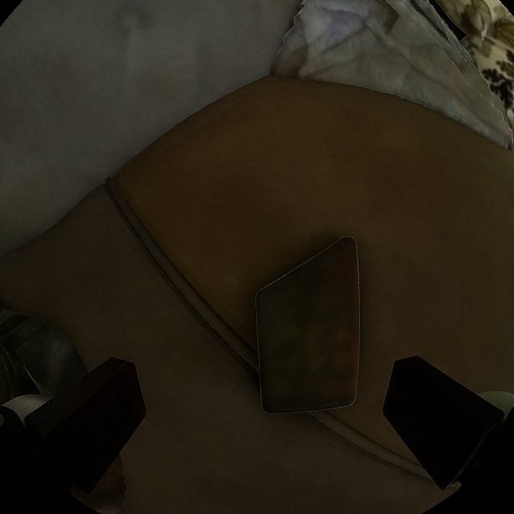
lateral correction for the grey marbled fabric @ (x=393, y=40): Right.
offset from gripper axis to pixel (x=266, y=17): Right 0.5 cm, up 29.9 cm.
tool-frame planar end effector move to the small dark flat block @ (x=325, y=336): Right 2.8 cm, up 0.2 cm.
measured fingertip distance to pixel (x=152, y=259): 10.8 cm.
